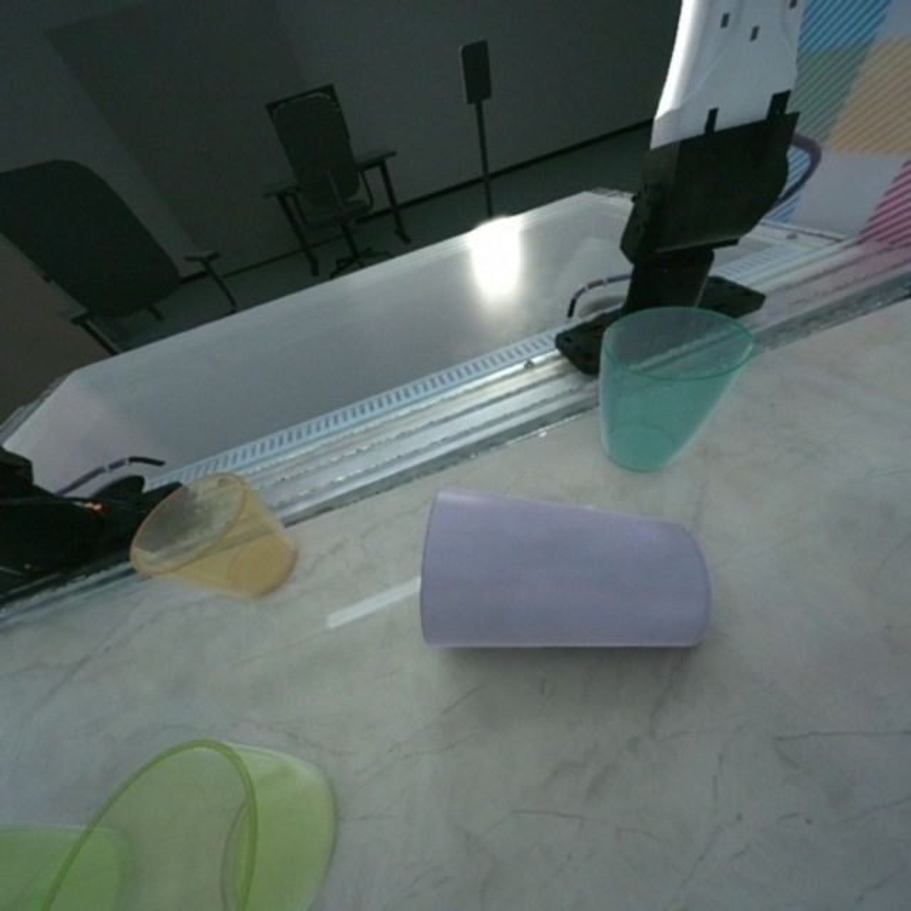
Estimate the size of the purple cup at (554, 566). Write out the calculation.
Physical span ≈ 12.9 cm
Opposite edges: (421, 566), (707, 566)
Apparent span = 707 - 421 = 286 px
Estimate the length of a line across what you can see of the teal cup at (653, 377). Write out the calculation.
Physical span ≈ 7.7 cm
Opposite edges: (602, 343), (711, 416)
Apparent span = √((711 - 602)² + (416 - 343)²) = 131 px
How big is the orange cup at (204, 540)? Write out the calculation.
Physical span ≈ 9.5 cm
Opposite edges: (164, 499), (261, 597)
Apparent span = √((261 - 164)² + (597 - 499)²) = 138 px
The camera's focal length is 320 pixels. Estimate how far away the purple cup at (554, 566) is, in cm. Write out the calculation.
Depth = focal length · physical span / apparent span = 320 · 12.9 / 286 = 14.4 cm
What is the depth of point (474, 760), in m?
0.165
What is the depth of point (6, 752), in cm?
21.5
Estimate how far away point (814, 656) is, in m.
0.164
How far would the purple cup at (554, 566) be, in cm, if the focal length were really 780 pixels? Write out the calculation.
Depth = focal length · physical span / apparent span = 780 · 12.9 / 286 = 35.2 cm
